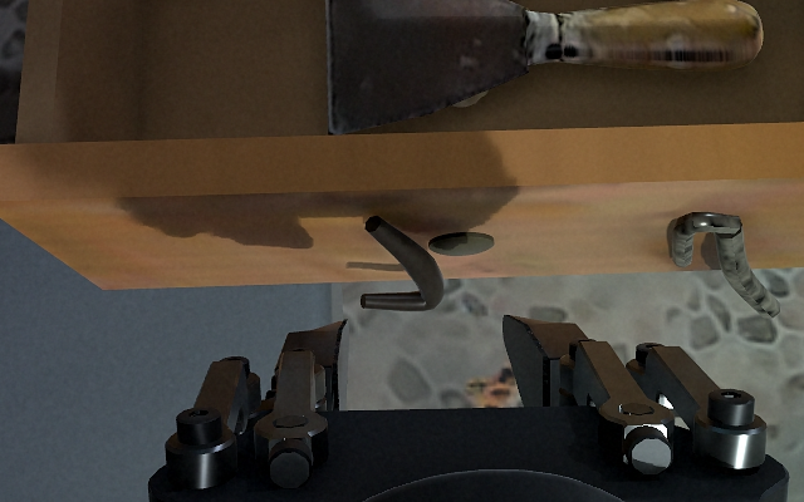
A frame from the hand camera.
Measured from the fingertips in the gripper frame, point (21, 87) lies 11.6 cm left, 6.7 cm up and 2.0 cm forward.
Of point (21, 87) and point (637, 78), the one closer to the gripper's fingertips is point (21, 87).
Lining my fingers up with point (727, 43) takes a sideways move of 11.8 cm right.
